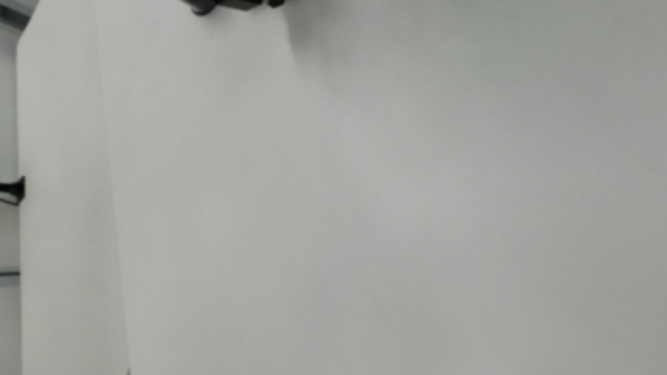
Query: What distance separates the spot at pixel 235,17 from the camera? Give it in mm.
Result: ~558 mm
Query: What distance separates the spot at pixel 27,213 from the camera? Give it in mm.
Result: ~972 mm
Query: What distance separates the spot at pixel 377,33 from the camera? Give it in mm.
Result: ~425 mm
